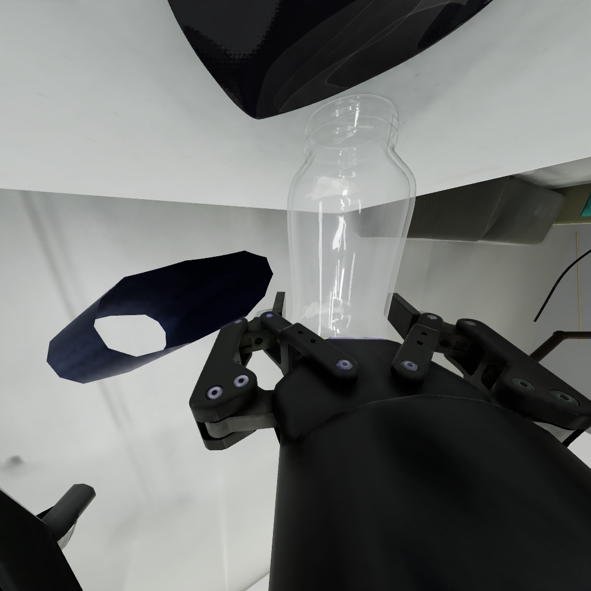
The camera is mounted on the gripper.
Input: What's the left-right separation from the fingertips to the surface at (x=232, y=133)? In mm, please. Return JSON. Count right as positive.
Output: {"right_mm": -80}
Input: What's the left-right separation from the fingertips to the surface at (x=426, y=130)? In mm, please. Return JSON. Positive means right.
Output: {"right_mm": 56}
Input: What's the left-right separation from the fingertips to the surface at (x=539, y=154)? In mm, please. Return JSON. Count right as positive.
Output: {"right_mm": 179}
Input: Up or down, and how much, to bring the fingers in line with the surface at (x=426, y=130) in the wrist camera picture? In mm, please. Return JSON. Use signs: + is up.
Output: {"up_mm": 122}
